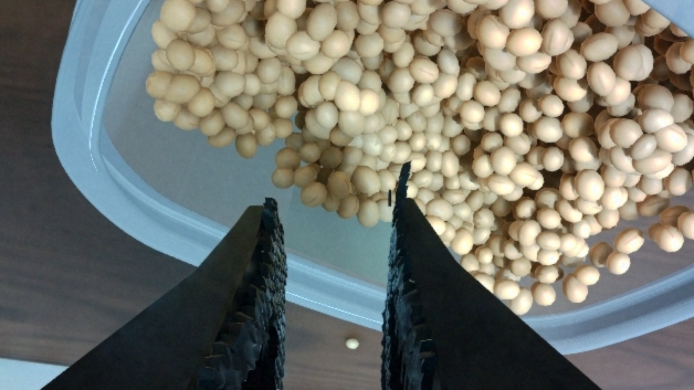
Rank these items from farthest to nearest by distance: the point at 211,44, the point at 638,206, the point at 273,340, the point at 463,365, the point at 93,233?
the point at 93,233, the point at 638,206, the point at 211,44, the point at 273,340, the point at 463,365

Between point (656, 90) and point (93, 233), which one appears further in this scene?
point (93, 233)

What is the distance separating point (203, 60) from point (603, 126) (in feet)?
0.31

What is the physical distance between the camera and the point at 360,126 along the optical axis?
155 millimetres

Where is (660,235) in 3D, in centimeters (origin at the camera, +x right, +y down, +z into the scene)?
(8.1, 1.1, 16.1)

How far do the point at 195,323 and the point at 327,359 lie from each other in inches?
12.32

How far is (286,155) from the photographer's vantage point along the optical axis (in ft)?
0.56

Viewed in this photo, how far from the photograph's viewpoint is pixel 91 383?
0.238 feet

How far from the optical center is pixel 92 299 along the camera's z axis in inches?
13.28

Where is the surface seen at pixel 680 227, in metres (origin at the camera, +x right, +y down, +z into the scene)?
(0.085, 0.008, 0.159)

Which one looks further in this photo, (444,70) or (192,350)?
(444,70)

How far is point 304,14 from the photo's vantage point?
13.6 centimetres

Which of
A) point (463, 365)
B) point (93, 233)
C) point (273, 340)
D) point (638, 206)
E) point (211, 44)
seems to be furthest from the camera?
point (93, 233)

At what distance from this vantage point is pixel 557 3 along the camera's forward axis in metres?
0.12

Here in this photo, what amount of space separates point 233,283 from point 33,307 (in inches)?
11.86

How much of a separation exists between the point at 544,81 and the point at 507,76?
11mm

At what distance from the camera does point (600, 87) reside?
0.440 feet

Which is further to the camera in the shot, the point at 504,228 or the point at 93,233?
the point at 93,233

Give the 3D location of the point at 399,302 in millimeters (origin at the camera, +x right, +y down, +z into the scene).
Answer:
(8, 17, 98)

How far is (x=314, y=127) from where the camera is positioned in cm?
16.1

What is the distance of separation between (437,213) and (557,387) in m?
0.11

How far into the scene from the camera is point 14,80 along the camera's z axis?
0.21 meters

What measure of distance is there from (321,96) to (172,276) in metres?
0.19
